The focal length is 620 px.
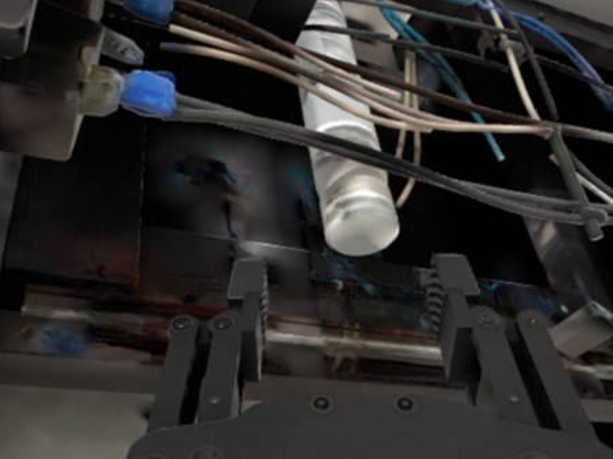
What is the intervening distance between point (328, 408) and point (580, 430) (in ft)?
0.160

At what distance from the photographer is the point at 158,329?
0.766 feet

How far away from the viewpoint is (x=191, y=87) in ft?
1.095

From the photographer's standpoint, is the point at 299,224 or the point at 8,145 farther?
the point at 299,224

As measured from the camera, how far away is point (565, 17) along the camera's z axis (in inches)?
13.00

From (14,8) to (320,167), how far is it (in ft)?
0.395

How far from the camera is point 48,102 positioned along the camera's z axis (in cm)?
12.7

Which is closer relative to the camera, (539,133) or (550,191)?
(539,133)

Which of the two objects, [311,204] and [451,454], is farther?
[311,204]

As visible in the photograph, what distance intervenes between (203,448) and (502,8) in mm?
214

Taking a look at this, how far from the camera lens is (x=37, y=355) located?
8.22 inches

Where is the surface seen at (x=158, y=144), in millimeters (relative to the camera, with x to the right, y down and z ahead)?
(-72, -41, 299)

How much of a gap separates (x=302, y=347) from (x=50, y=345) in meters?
0.098

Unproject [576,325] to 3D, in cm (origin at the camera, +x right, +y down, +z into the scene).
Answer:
(12.7, 4.5, 30.1)

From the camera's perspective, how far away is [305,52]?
7.22 inches

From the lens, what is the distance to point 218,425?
120mm

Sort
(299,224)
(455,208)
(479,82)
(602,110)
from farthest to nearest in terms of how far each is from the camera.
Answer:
1. (455,208)
2. (479,82)
3. (602,110)
4. (299,224)

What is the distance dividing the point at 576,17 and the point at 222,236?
0.711ft

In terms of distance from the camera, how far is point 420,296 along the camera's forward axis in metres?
0.305

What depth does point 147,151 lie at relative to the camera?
0.962 ft

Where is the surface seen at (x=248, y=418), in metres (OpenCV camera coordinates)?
(-0.011, 0.037, 0.122)

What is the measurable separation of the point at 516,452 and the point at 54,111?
11.4cm

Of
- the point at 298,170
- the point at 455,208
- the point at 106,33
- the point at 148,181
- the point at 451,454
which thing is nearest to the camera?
the point at 451,454
